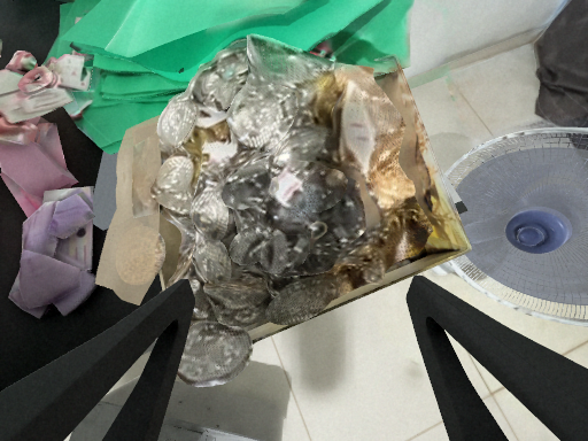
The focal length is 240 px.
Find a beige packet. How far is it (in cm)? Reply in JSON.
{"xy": [134, 263], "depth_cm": 16.0}
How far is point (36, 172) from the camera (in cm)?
22.0
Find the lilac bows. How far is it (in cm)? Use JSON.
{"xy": [51, 281], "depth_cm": 19.8}
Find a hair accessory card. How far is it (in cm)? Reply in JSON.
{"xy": [59, 71], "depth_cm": 25.8}
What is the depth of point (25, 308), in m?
0.21
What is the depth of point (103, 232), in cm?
23.2
